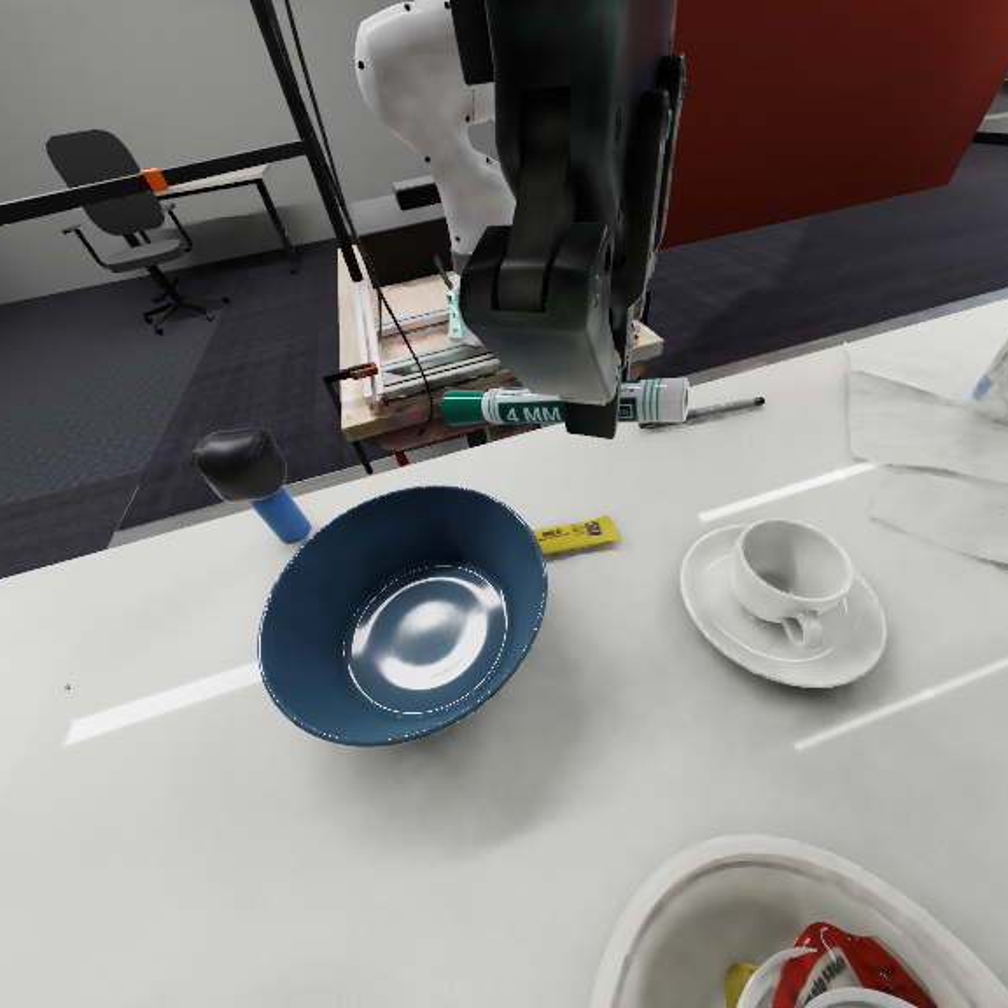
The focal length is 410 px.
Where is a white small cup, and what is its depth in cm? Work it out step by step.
Position in the image: (770, 550)
Edge pixels: (765, 619), (813, 526)
Size in pixels = sqrt((813 - 765)**2 + (619 - 526)**2) = 105 px
Actual size ~ 6.7 cm
Distance = focal length * actual size / size in pixels = 410 * 6.7 / 105 = 26.2 cm
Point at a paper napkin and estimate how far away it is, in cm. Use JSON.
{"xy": [877, 413], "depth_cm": 40.7}
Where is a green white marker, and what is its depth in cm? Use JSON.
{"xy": [634, 406], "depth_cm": 16.4}
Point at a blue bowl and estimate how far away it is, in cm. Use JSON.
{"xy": [466, 599], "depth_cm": 31.2}
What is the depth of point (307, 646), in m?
0.265
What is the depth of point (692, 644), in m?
0.276
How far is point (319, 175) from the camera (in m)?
1.010
